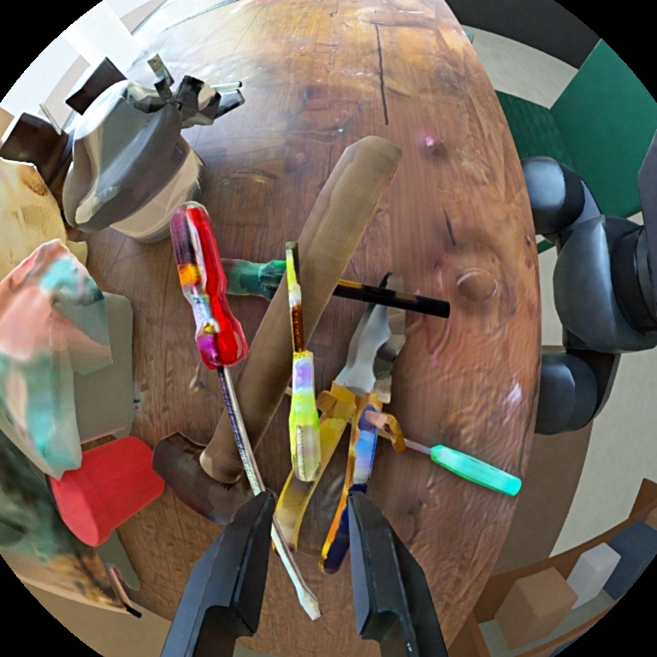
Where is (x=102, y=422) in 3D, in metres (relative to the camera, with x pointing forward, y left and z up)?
(0.144, 0.165, -0.068)

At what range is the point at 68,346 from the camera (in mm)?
108

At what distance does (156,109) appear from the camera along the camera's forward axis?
105 millimetres

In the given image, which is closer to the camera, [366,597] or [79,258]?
[366,597]

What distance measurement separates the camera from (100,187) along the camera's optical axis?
0.357 ft

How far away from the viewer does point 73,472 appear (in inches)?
3.89

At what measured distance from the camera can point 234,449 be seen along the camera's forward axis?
13.4 cm

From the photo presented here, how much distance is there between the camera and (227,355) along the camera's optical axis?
0.413 feet

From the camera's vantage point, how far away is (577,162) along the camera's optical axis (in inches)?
16.38

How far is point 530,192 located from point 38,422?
1.469 feet

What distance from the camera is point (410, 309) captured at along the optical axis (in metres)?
0.140

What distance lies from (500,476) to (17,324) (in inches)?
11.94

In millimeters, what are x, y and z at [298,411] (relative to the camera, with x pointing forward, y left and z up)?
(122, 14, -38)

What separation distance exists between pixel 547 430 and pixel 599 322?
4.99 inches

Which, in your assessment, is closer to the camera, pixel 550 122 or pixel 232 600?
pixel 232 600

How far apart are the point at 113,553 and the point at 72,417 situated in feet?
0.711

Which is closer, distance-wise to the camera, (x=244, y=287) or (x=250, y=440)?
(x=250, y=440)
